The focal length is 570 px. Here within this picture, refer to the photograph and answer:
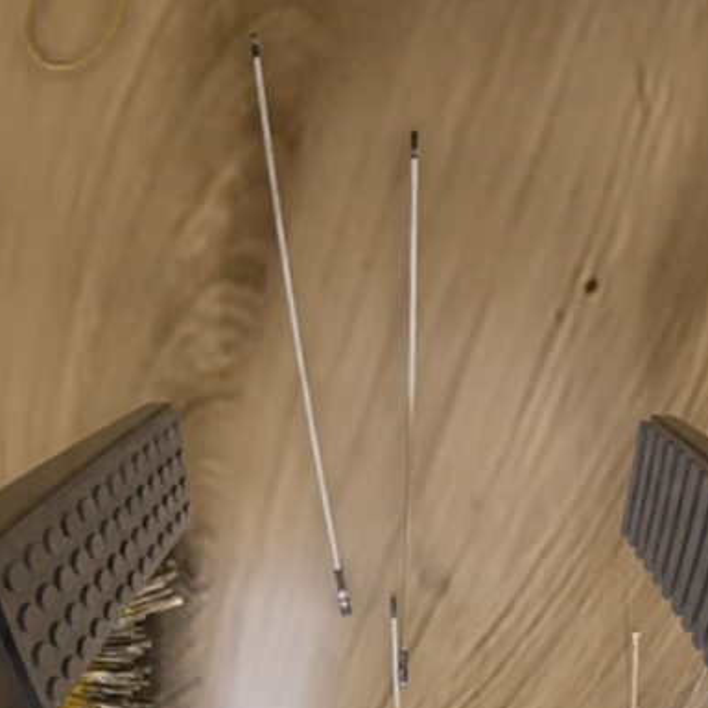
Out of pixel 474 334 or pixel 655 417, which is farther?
pixel 474 334

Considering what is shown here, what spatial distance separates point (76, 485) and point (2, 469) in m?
0.092

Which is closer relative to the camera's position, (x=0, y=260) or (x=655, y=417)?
(x=655, y=417)

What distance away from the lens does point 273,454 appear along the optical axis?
0.123 m

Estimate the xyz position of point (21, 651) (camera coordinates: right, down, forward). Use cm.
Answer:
(-3.6, 2.9, 4.6)

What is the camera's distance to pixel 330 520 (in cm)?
12.3

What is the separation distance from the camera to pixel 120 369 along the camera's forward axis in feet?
0.402

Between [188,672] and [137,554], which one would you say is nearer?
[137,554]

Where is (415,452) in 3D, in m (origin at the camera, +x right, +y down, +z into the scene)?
(0.013, 0.021, 0.120)

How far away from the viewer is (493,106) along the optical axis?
106 mm

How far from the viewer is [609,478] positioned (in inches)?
4.61

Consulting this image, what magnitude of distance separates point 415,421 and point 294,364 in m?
0.028

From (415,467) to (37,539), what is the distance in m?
0.084

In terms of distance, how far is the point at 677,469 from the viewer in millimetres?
73

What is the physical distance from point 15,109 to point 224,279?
71mm

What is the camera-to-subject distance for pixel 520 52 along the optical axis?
0.103 meters

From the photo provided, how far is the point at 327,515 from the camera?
123 mm
